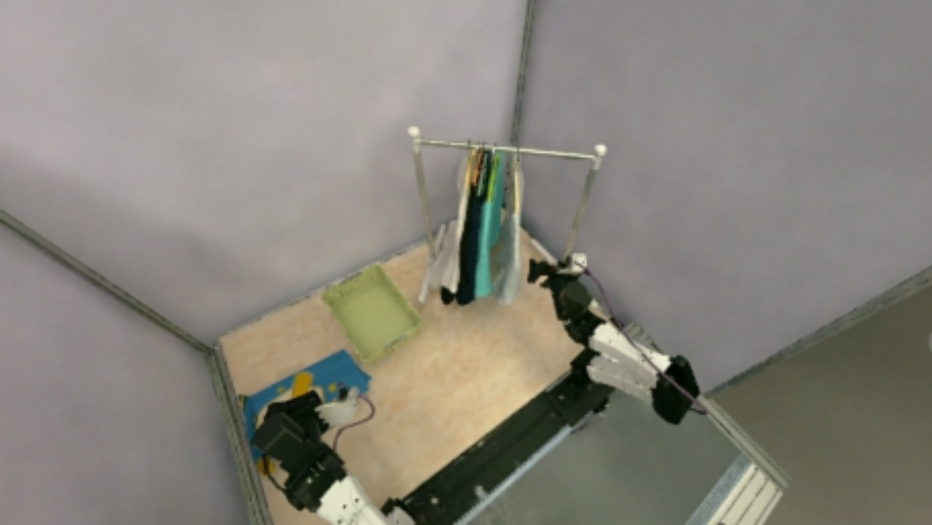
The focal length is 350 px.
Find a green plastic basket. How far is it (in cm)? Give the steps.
Position in the image: (373, 319)
Endpoints: (343, 332), (402, 293)
Size in the image = √((402 − 343)² + (332 − 293)²) = 71 px
Actual size ≈ 22.6 cm
Depth = focal length × actual size / size in the image = 350 × 22.6 / 71 = 111.4 cm
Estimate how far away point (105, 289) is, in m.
0.82
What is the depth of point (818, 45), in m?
0.57
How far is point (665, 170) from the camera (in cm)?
88.7
